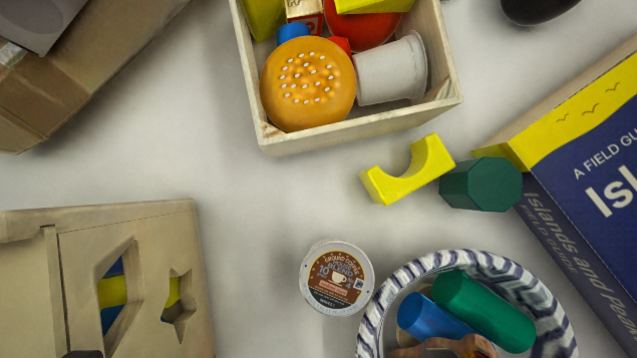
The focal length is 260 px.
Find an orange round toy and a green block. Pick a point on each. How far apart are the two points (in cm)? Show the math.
Orange round toy: at (301, 90), depth: about 17.6 cm
Green block: at (465, 296), depth: about 17.6 cm
Offset across the image: about 17.9 cm
Depth offset = 17.6 - 17.6 = 0.0 cm
Total distance = sqrt(offset across the image^2 + depth offset^2) = sqrt(17.9^2 + 0.0^2) = 17.9 cm
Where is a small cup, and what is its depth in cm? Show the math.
Location: (335, 288)
Edge pixels: (302, 261), (371, 296)
Apparent size = sqrt((371 - 302)^2 + (296 - 261)^2) = 77 px
Real size: about 5.0 cm
Distance = focal length * real size / apparent size = 260 * 5.0 / 77 = 16.9 cm
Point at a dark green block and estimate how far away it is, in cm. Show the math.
Location: (458, 191)
Edge pixels: (478, 210), (482, 157)
Apparent size = sqrt((482 - 478)^2 + (210 - 157)^2) = 53 px
Real size: about 3.7 cm
Distance = focal length * real size / apparent size = 260 * 3.7 / 53 = 18.2 cm
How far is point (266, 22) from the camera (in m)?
0.205
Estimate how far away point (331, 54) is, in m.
0.175
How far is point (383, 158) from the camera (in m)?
0.221
